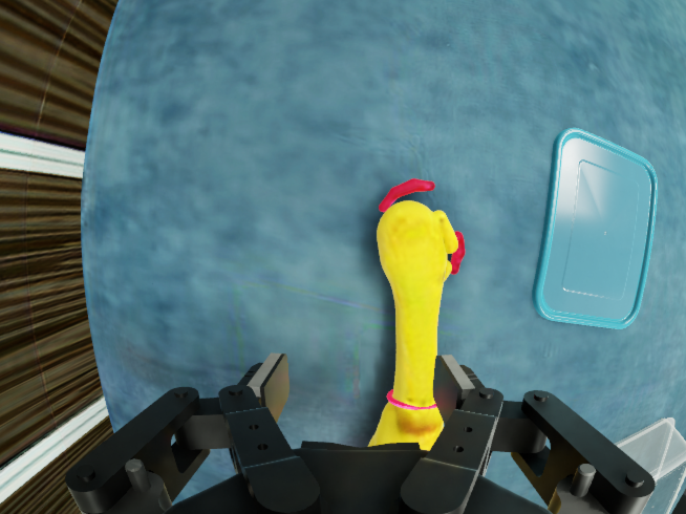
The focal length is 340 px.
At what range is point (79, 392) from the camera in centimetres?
49.5

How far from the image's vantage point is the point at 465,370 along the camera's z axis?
0.129 metres

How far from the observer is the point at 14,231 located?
340 millimetres

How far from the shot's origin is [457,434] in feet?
0.229

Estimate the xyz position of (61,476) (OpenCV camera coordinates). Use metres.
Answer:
(-0.626, 0.469, 0.435)

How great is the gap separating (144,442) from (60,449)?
0.668m

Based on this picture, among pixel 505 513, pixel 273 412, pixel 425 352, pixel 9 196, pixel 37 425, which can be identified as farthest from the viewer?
pixel 37 425

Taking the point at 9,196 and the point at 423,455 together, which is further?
the point at 9,196

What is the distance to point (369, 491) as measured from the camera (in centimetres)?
5.9

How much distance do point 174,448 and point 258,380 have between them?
0.041 metres

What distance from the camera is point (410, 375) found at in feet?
0.610

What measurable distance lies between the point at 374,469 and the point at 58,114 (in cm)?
61.3

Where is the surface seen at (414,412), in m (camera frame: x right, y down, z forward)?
(0.042, 0.093, 0.183)

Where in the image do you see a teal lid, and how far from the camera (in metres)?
[596, 232], 0.194 metres

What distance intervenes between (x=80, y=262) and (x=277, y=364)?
24.09 inches

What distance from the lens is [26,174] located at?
34.8cm

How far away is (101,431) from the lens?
0.594 m

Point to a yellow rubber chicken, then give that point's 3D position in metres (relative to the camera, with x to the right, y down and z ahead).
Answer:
[401, 242], at (0.031, -0.008, 0.178)

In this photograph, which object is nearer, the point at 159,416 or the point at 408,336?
the point at 159,416
